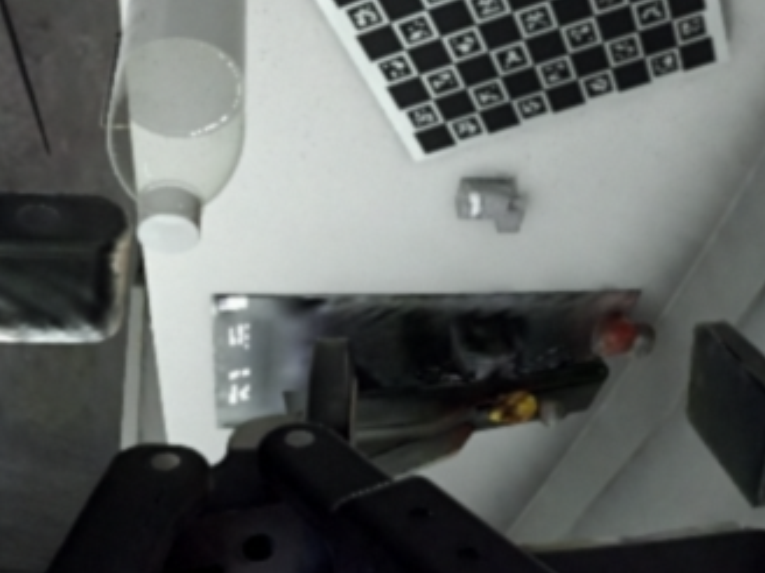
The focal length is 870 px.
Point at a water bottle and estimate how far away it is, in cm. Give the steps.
Position in the image: (199, 45)
Edges: (121, 45), (246, 49)
Size in the image = sqrt((246 - 121)^2 + (49 - 45)^2) = 125 px
Real size ≈ 6.9 cm
Distance from the camera = focal length * real size / size in the image = 870 * 6.9 / 125 = 48.0 cm
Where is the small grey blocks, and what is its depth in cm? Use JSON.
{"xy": [479, 203], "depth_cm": 80.6}
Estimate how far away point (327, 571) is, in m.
0.119
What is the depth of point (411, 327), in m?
0.993
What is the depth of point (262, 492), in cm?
11.5
